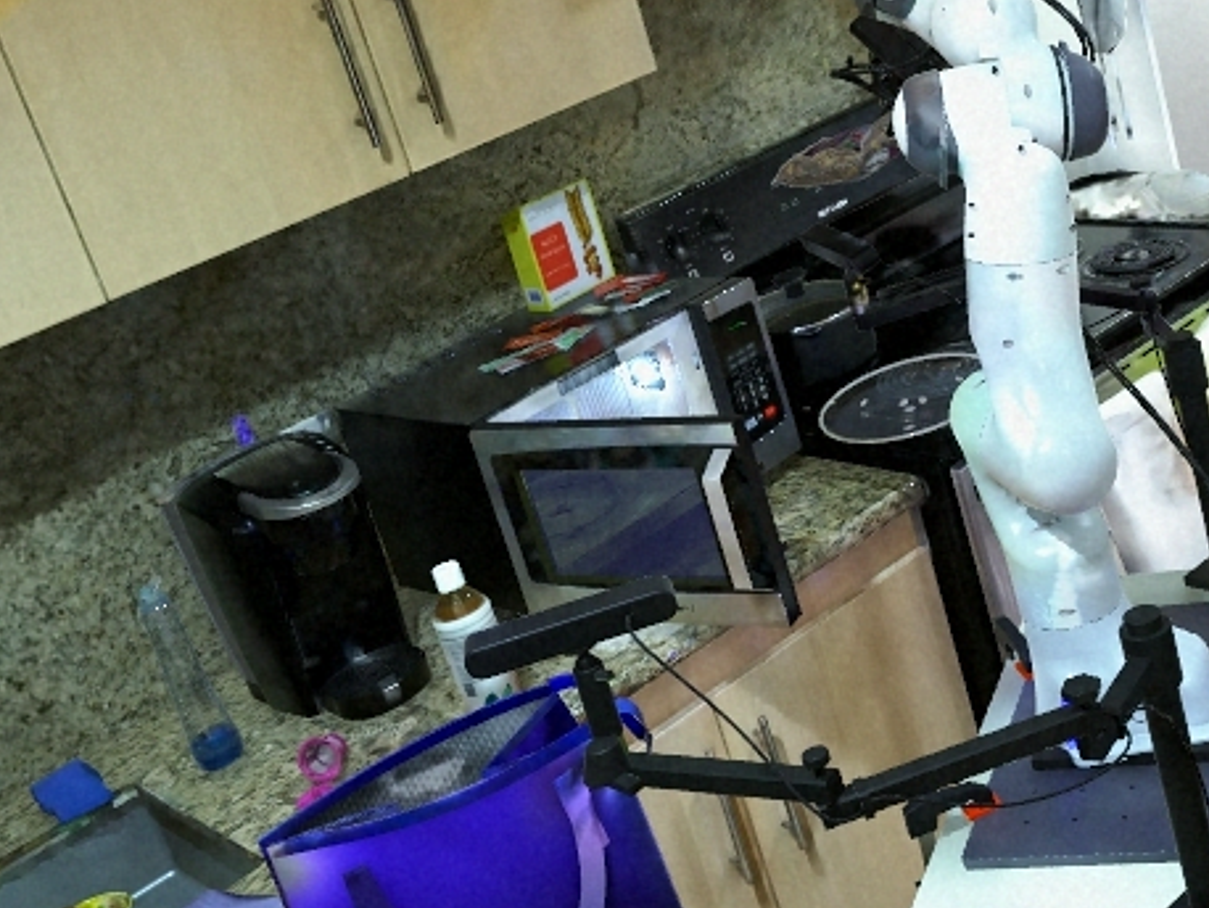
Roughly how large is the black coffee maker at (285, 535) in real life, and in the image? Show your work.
Real size ≈ 29.9 cm
Opposite edges: (250, 447), (339, 669)
Size in pixels = √((339 − 250)² + (669 − 447)²) = 239 px
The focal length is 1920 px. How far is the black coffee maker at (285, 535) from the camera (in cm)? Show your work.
Distance from the camera = focal length × real size / size in pixels = 1920 × 29.9 / 239 = 240.2 cm
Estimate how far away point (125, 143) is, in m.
2.110
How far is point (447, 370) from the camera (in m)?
2.552
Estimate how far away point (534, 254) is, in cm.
266.9
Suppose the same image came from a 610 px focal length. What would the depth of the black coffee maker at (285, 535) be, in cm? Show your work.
Distance from the camera = focal length × real size / size in pixels = 610 × 29.9 / 239 = 76.3 cm
